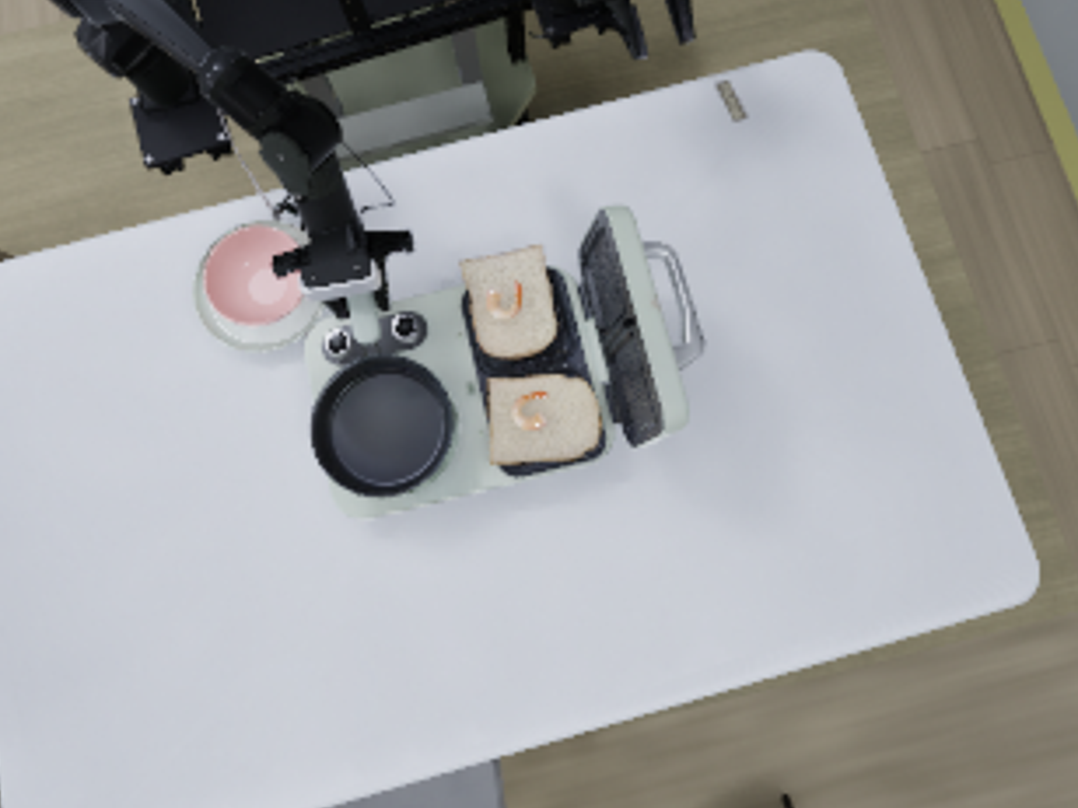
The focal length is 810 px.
width (the black round frying pan at (400, 442)) (metres) = 0.161
the bread slice at (491, 334) ↔ the black round frying pan at (400, 442) distance (metres) = 0.169
